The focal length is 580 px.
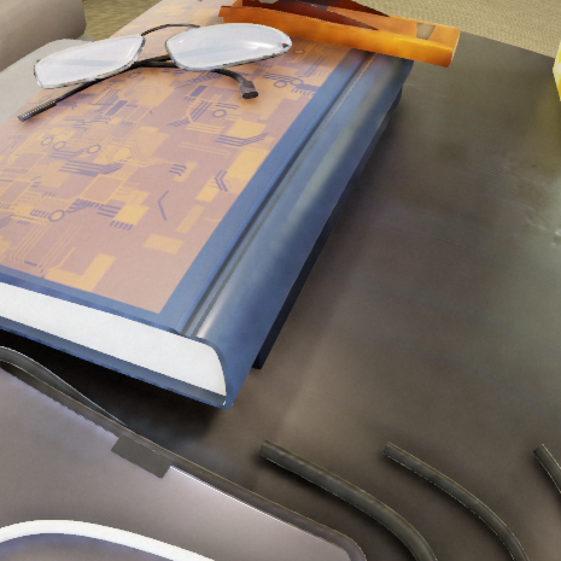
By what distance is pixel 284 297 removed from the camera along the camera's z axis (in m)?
0.203

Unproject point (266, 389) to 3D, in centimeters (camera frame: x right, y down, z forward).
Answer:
(-0.5, 3.9, 20.6)

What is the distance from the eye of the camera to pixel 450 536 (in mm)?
166

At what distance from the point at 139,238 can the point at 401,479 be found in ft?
0.387

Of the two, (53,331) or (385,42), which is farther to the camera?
(385,42)

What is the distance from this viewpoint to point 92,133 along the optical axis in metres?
0.231

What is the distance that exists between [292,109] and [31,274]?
0.408 ft

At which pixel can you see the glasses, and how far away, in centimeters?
(83,62), 25.3 centimeters

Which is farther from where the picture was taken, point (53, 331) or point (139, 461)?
point (53, 331)

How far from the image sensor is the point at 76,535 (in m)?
0.156

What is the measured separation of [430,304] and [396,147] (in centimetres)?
11.0

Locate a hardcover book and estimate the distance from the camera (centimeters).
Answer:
(162, 247), 18.3 centimeters

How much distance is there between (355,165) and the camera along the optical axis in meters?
0.254

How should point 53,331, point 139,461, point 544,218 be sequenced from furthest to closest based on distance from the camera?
point 544,218
point 53,331
point 139,461

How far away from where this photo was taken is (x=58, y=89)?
26.9cm

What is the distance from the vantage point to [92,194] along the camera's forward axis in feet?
0.667

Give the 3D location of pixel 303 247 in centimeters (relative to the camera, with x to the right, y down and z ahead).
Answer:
(0.8, -1.2, 20.8)

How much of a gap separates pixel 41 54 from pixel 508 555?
1261mm

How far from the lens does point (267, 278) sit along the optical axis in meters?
0.181
